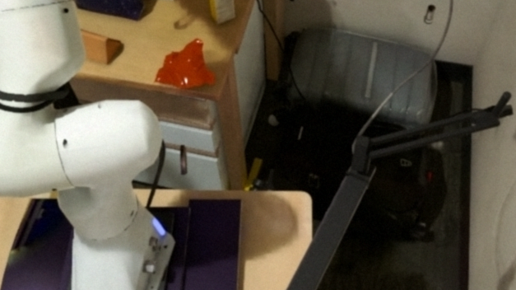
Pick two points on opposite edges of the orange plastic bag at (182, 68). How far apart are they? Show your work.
True size ≈ 12.6 cm
Edges: (154, 79), (204, 61)
Size in the image = √((204 - 154)² + (79 - 61)²) = 53 px
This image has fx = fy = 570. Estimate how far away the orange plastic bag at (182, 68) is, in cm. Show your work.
Distance = focal length × true size / size in the image = 570 × 12.6 / 53 = 135.5 cm
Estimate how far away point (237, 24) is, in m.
1.47
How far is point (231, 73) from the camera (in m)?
1.51
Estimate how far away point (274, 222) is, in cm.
114.8
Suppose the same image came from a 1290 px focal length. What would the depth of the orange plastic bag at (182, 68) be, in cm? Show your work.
Distance = focal length × true size / size in the image = 1290 × 12.6 / 53 = 306.7 cm
